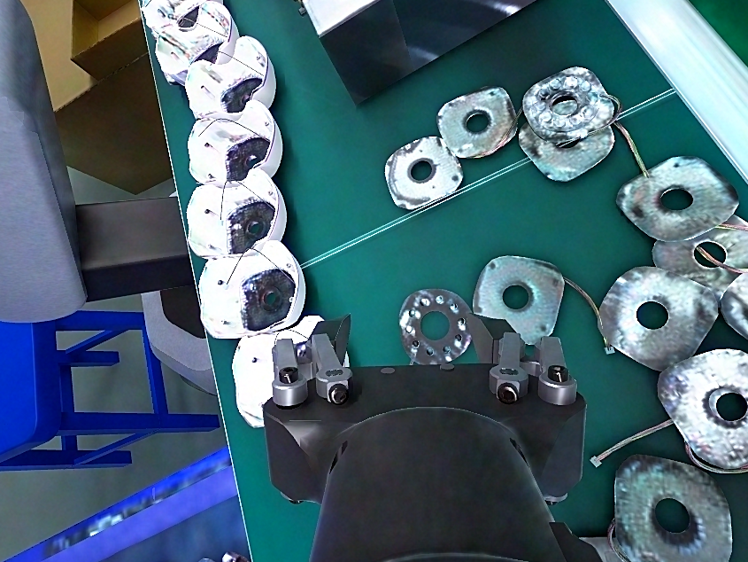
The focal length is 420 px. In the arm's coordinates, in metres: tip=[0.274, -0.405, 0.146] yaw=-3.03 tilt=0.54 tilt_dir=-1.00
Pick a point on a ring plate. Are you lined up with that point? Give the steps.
Ring plate: pixel (707, 191)
Spot straight below the gripper: (432, 333)
Error right in the image ~ 0.181 m
Error up in the image ~ 0.081 m
Image right, in the arm's axes = (cos(yaw), sin(yaw)) = (cos(-3.03), sin(-3.03)) = (-0.994, -0.111)
Image up, in the arm's axes = (-sin(yaw), cos(yaw)) = (0.111, -0.994)
Move = error right * image right + error up * image up = 0.181 * (-0.994, -0.111) + 0.081 * (0.111, -0.994) = (-0.171, -0.101) m
Goal = tip + move = (0.274, -0.405) + (-0.171, -0.101) = (0.103, -0.506) m
Length of the move = sqrt((-0.171)**2 + (-0.101)**2) = 0.199 m
Lined up (within 0.02 m)? 0.199 >= 0.02, so no
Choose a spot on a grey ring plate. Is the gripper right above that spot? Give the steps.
Grey ring plate: pixel (536, 271)
Spot straight below the gripper: (432, 333)
Error right in the image ~ 0.076 m
Error up in the image ~ 0.040 m
Image right, in the arm's axes = (cos(yaw), sin(yaw)) = (cos(-3.03), sin(-3.03)) = (-0.994, -0.111)
Image up, in the arm's axes = (-sin(yaw), cos(yaw)) = (0.111, -0.994)
Move = error right * image right + error up * image up = 0.076 * (-0.994, -0.111) + 0.040 * (0.111, -0.994) = (-0.071, -0.048) m
Goal = tip + move = (0.274, -0.405) + (-0.071, -0.048) = (0.203, -0.453) m
Length of the move = sqrt((-0.071)**2 + (-0.048)**2) = 0.086 m
Lined up (within 0.02 m)? 0.086 >= 0.02, so no
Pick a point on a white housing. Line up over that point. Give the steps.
White housing: pixel (235, 289)
Spot straight below the gripper: (432, 333)
Error right in the image ~ -0.168 m
Error up in the image ~ 0.044 m
Image right, in the arm's axes = (cos(yaw), sin(yaw)) = (cos(-3.03), sin(-3.03)) = (-0.994, -0.111)
Image up, in the arm's axes = (-sin(yaw), cos(yaw)) = (0.111, -0.994)
Move = error right * image right + error up * image up = -0.168 * (-0.994, -0.111) + 0.044 * (0.111, -0.994) = (0.172, -0.025) m
Goal = tip + move = (0.274, -0.405) + (0.172, -0.025) = (0.446, -0.430) m
Length of the move = sqrt(0.172**2 + (-0.025)**2) = 0.174 m
Lined up already (within 0.02 m)? 0.174 >= 0.02, so no
